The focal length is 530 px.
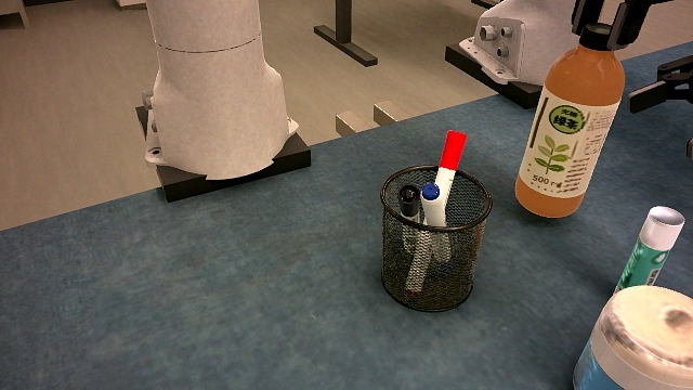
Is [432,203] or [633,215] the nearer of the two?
[432,203]

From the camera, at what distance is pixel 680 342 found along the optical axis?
334 mm

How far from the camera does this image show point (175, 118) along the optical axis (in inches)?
22.34

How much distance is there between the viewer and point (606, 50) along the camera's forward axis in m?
0.444

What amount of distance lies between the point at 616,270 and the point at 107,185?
1.781m

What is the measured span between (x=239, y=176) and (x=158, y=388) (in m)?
0.256

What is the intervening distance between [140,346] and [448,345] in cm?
24.9

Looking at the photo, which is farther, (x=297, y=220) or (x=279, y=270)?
(x=297, y=220)

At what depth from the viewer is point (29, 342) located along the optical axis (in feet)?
1.423

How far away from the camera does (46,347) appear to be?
0.430 m

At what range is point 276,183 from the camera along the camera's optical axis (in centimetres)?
61.5

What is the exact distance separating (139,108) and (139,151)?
1.472 metres

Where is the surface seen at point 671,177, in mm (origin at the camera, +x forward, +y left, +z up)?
(626, -381, 21)

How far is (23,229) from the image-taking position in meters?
0.550

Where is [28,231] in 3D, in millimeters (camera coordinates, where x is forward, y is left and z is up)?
(547, 325, -37)

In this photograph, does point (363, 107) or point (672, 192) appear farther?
point (363, 107)

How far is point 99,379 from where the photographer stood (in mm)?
406
